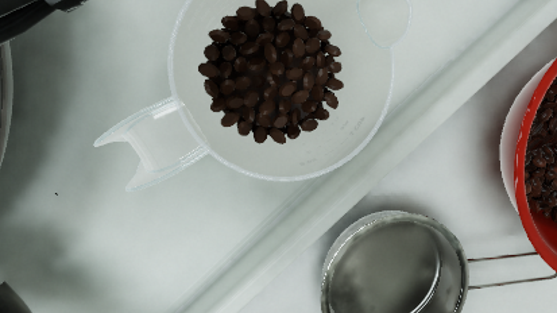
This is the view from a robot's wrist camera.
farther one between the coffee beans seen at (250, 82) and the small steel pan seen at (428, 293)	the small steel pan
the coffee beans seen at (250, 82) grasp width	0.067 meters
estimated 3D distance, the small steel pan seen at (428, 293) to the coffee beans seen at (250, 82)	0.192 meters
